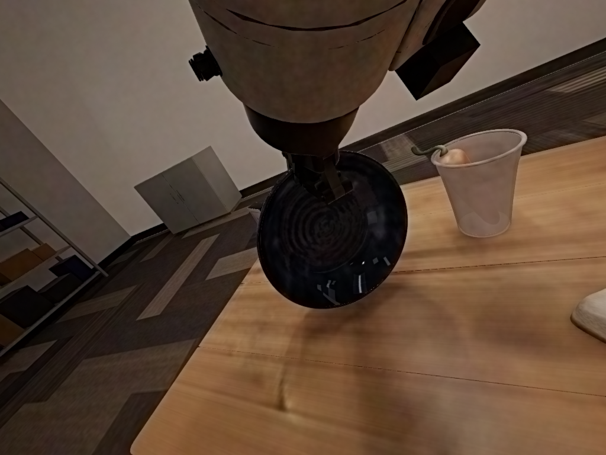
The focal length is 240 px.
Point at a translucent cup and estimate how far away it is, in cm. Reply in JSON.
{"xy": [476, 181], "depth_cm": 31.1}
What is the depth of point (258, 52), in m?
0.077
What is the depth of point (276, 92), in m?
0.094
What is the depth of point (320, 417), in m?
0.264
